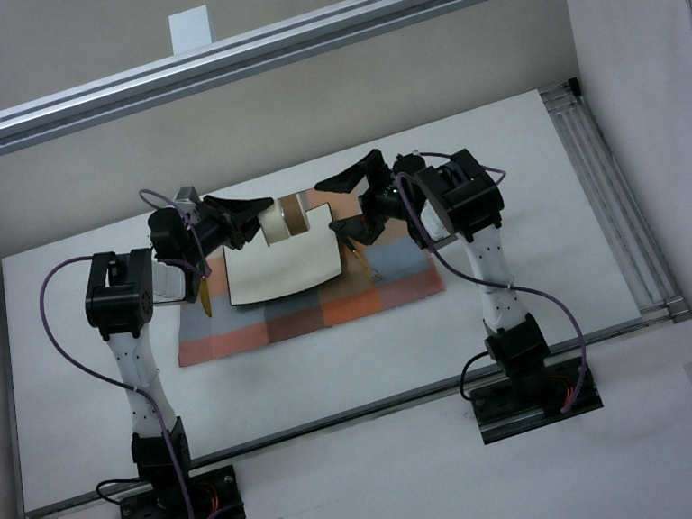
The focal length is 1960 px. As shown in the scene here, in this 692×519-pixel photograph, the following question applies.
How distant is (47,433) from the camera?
347.2cm

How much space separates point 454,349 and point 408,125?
646 mm

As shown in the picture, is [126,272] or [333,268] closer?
[126,272]

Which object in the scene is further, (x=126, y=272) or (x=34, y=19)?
(x=34, y=19)

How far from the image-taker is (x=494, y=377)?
3.315m

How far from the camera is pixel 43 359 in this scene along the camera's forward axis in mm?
3623

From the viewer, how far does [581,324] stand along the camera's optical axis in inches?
131.32

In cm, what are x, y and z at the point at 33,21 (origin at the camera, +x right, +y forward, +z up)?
(-56.6, 355.3, 43.2)

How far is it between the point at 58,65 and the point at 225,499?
3.007 ft

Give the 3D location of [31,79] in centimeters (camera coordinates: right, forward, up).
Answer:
(-58.3, 363.2, 33.3)

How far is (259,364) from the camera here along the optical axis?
3.465 metres

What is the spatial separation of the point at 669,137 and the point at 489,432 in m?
0.579

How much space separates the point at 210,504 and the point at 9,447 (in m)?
0.491

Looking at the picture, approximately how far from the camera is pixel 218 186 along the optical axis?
12.688 ft

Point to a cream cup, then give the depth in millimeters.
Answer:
(282, 224), 3390 millimeters

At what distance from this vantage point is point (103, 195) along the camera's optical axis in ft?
12.573

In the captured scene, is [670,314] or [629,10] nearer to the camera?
[629,10]

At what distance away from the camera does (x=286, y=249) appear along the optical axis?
366.4 cm
